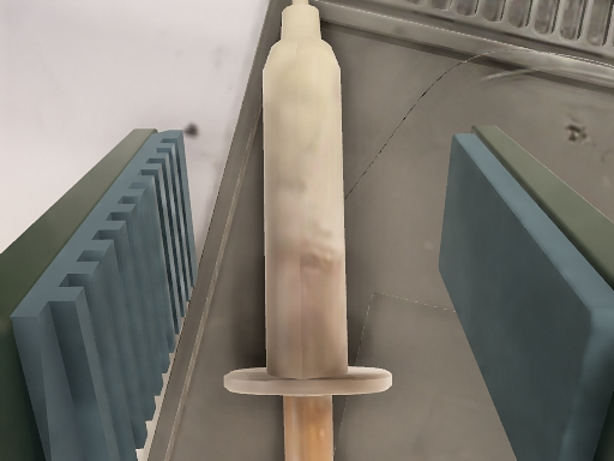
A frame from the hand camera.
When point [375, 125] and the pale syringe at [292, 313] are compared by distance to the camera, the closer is the pale syringe at [292, 313].
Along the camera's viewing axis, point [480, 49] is 0.14 m out.
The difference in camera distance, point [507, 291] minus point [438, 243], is -0.08 m.
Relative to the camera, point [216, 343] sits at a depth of 0.14 m.
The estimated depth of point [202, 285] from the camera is 0.13 m.
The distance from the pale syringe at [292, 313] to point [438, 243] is 0.04 m.
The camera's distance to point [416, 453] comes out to 0.13 m.
